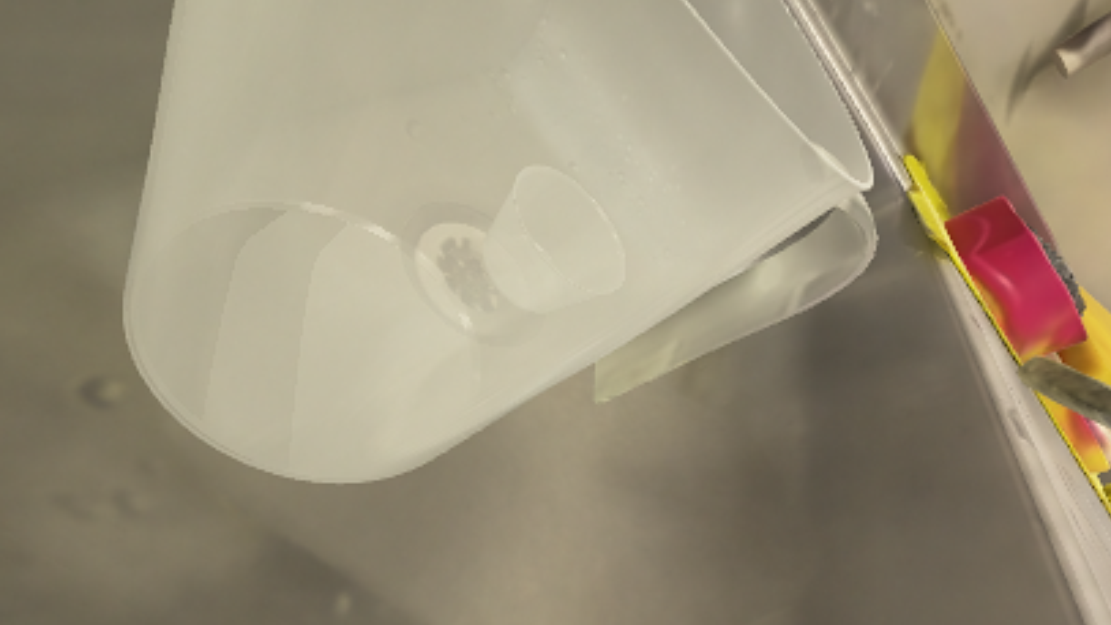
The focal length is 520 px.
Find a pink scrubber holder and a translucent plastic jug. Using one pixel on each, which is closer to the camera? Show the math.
Pink scrubber holder: at (981, 233), depth ≈ 33.6 cm
Translucent plastic jug: at (435, 58), depth ≈ 6.0 cm
Comparison: 6.0 < 33.6
Answer: translucent plastic jug
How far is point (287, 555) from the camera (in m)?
0.14
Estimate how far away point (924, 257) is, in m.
0.29
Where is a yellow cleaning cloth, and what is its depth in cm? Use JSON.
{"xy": [934, 230], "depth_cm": 29.6}
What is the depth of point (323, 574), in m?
0.15
